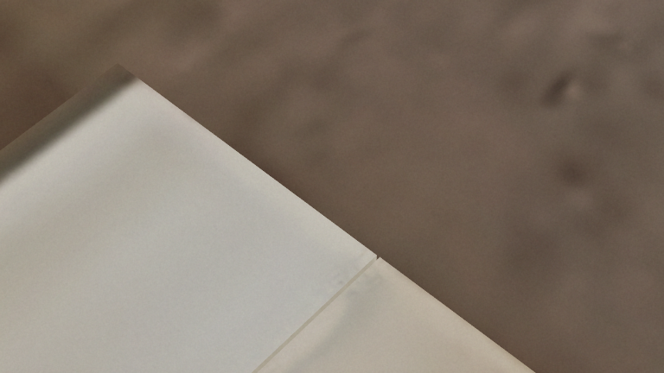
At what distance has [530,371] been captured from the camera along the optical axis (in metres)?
0.307

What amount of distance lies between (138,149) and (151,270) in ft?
0.106

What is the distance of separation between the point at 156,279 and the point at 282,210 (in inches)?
1.20

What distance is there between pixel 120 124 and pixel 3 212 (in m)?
0.033

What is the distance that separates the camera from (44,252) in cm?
32.4

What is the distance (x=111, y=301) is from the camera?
31.6cm

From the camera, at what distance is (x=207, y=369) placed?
30.6 cm

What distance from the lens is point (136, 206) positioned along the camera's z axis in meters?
0.332

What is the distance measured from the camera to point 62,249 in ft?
1.064

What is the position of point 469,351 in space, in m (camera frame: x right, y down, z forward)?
(0.026, 0.032, 0.309)

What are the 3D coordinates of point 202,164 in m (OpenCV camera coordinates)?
(-0.027, -0.005, 0.339)

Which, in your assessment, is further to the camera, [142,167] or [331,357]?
[142,167]

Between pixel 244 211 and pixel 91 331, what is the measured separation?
4.1 centimetres

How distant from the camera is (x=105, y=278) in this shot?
32.0 cm

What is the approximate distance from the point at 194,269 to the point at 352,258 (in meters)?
0.032

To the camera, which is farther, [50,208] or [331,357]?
[50,208]

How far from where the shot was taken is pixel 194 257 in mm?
323

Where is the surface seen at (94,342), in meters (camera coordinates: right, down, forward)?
(-0.046, 0.030, 0.310)

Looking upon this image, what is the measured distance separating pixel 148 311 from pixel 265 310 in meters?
0.023

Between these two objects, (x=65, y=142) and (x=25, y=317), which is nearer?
(x=25, y=317)

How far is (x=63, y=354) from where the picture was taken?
1.011 feet
